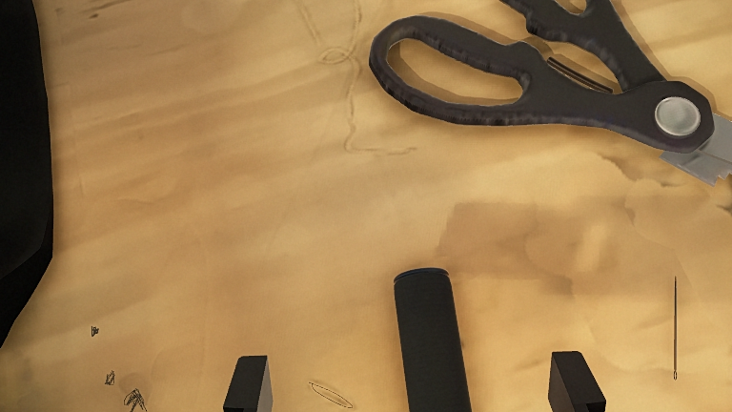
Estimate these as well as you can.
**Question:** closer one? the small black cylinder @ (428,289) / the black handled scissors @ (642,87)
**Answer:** the small black cylinder

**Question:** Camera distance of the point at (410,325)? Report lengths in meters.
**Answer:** approximately 0.233 meters

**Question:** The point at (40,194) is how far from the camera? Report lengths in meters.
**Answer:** approximately 0.277 meters

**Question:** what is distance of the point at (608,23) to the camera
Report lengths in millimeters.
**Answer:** approximately 282 millimeters

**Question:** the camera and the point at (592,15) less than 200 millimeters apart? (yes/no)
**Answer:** no

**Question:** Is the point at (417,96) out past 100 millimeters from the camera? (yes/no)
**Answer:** yes

